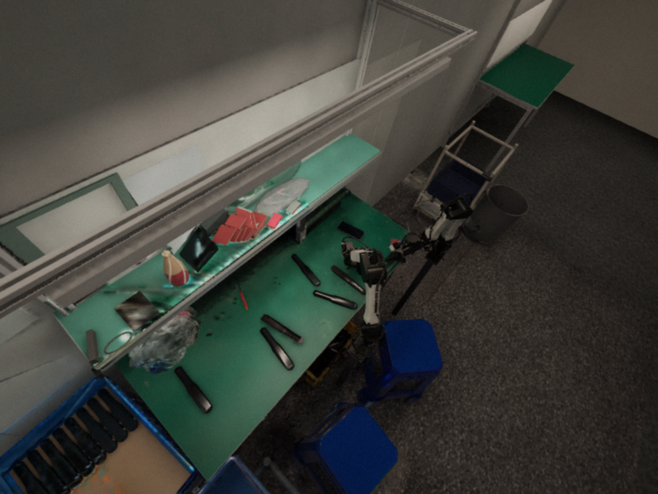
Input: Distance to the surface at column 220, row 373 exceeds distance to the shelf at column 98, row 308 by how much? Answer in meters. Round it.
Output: 0.3 meters
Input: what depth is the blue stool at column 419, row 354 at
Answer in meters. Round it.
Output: 1.8 meters
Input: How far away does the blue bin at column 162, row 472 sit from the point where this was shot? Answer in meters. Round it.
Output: 1.2 meters
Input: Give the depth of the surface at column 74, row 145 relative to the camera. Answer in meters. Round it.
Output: 0.8 meters
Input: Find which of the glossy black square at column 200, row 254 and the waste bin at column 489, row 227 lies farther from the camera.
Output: the waste bin
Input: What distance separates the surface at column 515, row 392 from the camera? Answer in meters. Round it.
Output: 2.3 meters
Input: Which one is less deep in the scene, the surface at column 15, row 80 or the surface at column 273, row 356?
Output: the surface at column 15, row 80
